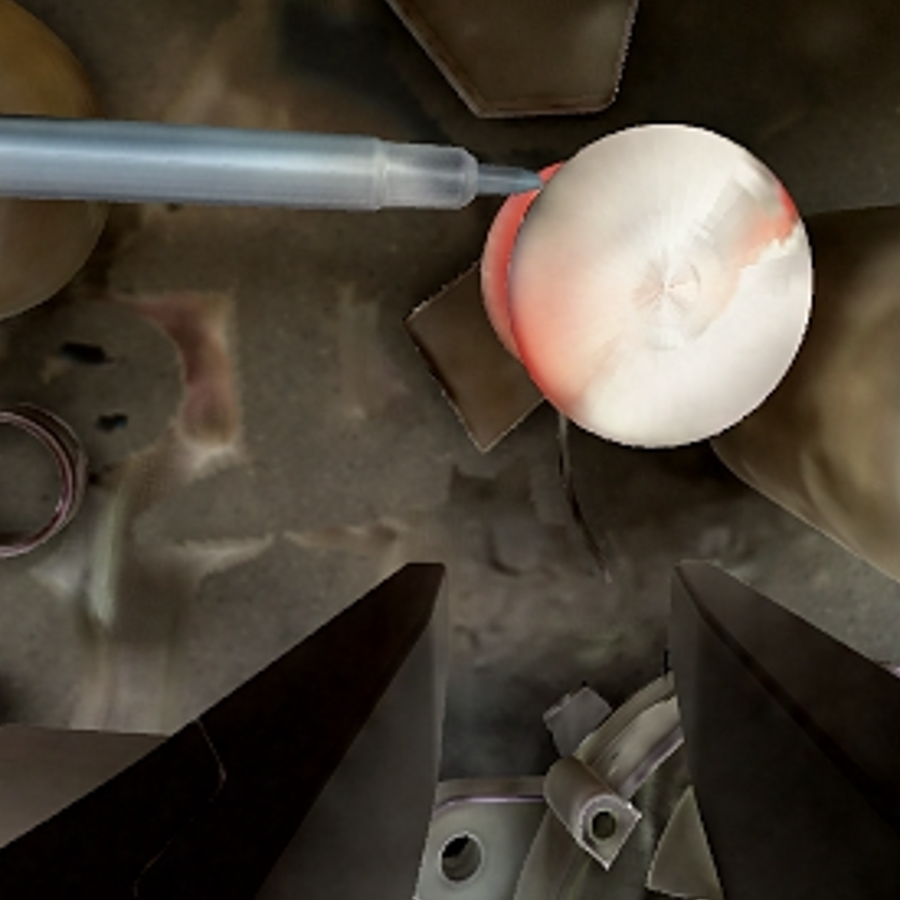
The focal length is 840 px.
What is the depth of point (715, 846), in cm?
7.0
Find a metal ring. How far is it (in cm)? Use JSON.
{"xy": [67, 446], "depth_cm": 19.5}
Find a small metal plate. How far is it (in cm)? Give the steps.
Position in the image: (505, 391)
Opposite edges: (439, 291), (520, 421)
Span in pixels = √((520 − 439)² + (421 − 291)²) = 153 px
True span ≈ 3.9 cm
Depth = focal length × true span ÷ span in pixels = 840 × 3.9 ÷ 153 = 21.4 cm
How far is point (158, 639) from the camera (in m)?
0.212
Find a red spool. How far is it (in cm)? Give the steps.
Position in the image: (600, 256)
Opposite edges: (533, 379), (782, 186)
Span in pixels = √((782 − 533)² + (379 − 186)²) = 315 px
True span ≈ 5.5 cm
Depth = focal length × true span ÷ span in pixels = 840 × 5.5 ÷ 315 = 14.7 cm
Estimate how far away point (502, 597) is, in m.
0.223
